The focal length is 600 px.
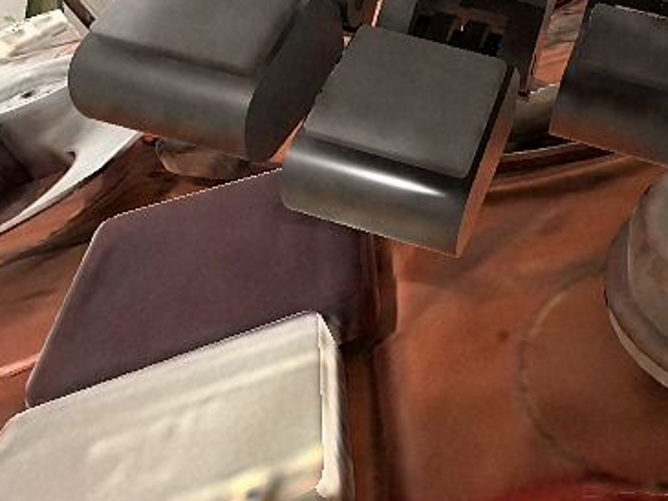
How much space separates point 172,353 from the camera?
0.431ft

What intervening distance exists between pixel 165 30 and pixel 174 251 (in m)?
0.074

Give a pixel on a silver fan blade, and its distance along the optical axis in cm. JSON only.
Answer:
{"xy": [10, 130], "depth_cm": 29.5}

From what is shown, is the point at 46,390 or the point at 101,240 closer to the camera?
the point at 46,390

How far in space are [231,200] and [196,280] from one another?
0.034m

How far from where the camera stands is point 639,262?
8.4 centimetres

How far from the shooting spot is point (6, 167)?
0.998 feet

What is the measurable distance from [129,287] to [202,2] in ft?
0.252

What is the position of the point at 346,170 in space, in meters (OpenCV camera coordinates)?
(0.003, -0.012, 0.092)

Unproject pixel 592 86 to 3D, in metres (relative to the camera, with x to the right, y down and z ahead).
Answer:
(0.048, -0.031, 0.101)

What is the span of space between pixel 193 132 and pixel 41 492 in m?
0.060

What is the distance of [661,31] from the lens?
10.3 cm

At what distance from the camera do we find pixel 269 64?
0.095 m

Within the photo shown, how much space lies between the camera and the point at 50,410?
12.9cm

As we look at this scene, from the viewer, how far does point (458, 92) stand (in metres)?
0.090

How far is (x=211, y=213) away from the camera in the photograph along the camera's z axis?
17.3 centimetres
